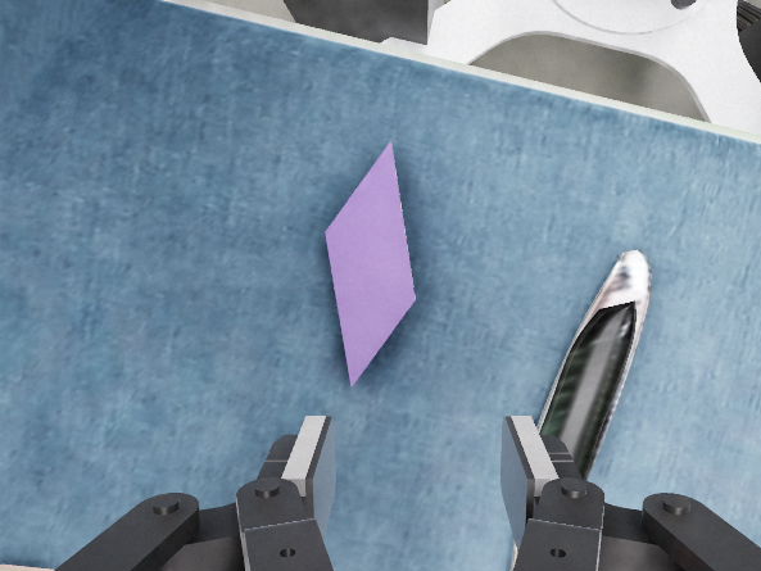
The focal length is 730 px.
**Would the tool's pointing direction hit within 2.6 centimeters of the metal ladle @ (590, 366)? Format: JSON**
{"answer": false}

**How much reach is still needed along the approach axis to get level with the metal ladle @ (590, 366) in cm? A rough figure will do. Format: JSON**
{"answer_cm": 5}

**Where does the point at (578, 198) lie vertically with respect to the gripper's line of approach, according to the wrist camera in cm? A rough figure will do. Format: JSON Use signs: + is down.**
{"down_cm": -6}

